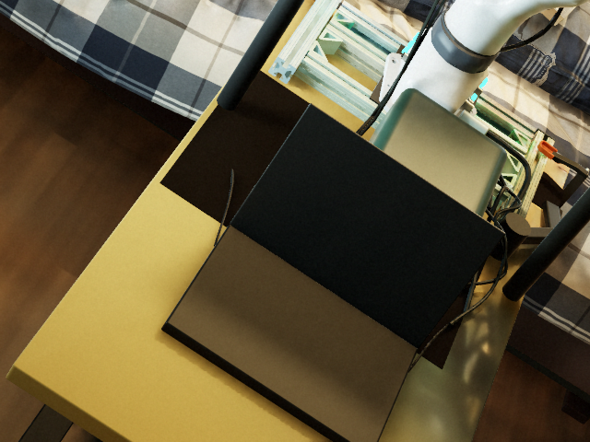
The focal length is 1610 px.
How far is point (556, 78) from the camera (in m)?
3.269
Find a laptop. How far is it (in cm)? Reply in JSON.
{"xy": [412, 248], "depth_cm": 236.0}
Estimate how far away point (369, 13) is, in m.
3.178
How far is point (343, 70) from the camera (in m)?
2.835
